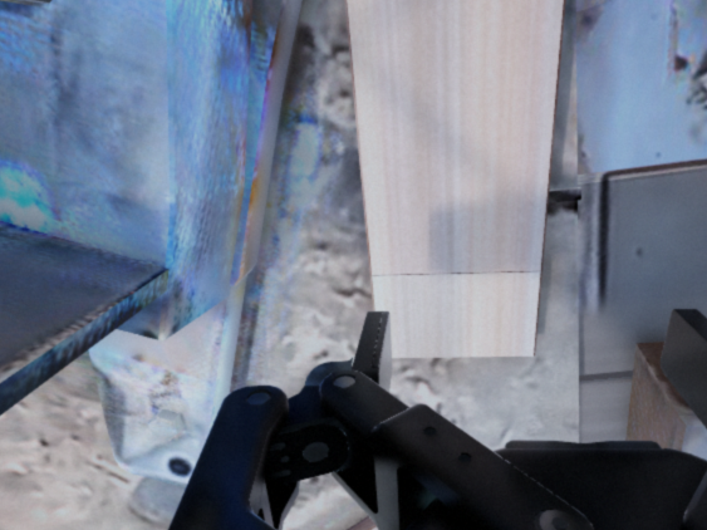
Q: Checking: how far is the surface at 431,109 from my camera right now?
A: ~7.7 inches.
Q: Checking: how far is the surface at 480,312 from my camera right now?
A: ~8.8 inches.
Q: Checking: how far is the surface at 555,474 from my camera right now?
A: ~3.3 inches.
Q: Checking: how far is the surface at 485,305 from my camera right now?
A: ~8.7 inches.
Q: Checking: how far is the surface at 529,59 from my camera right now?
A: ~7.2 inches.
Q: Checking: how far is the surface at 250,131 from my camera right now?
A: ~8.3 inches.
